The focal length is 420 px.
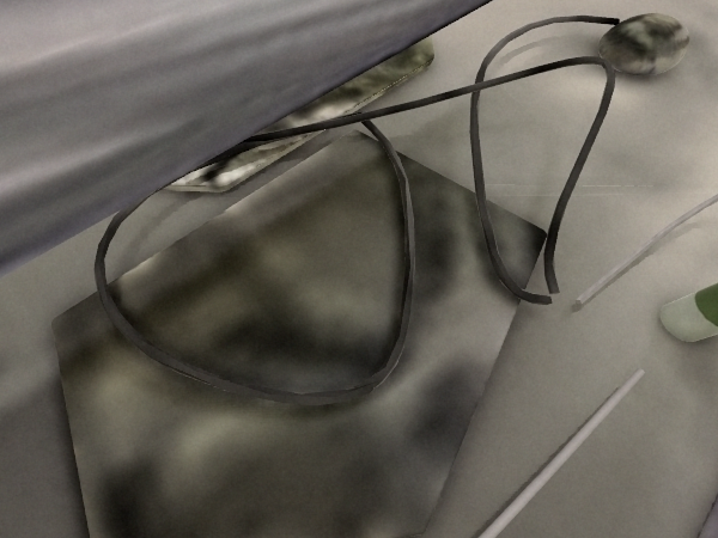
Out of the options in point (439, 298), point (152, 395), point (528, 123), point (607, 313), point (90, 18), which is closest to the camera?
point (90, 18)

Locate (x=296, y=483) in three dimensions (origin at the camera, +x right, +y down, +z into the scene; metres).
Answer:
(-0.030, 0.092, 0.187)

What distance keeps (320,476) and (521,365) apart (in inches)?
5.05

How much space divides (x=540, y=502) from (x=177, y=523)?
165 mm

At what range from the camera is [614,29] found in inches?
17.20

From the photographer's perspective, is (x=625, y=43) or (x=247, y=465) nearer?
(x=247, y=465)

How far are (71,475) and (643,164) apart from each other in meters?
0.43

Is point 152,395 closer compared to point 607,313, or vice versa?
point 152,395

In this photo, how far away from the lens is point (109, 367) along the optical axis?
18.2 cm

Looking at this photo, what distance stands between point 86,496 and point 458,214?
247 mm

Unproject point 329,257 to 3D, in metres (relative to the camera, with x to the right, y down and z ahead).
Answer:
(-0.020, -0.007, 0.243)

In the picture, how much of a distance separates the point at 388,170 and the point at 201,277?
0.469ft

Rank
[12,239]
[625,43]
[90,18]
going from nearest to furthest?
1. [90,18]
2. [12,239]
3. [625,43]

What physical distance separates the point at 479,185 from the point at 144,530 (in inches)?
10.07

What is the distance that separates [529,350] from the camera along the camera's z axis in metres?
0.27

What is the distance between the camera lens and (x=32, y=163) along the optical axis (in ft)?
0.28

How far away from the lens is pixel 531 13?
0.45 meters

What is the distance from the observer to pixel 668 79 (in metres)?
0.45

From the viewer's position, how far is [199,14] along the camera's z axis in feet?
0.31

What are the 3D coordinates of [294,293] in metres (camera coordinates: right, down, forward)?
(-0.038, 0.013, 0.227)

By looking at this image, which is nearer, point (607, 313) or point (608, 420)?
point (608, 420)

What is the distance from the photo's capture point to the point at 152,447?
17.5 centimetres

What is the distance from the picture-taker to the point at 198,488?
0.17m
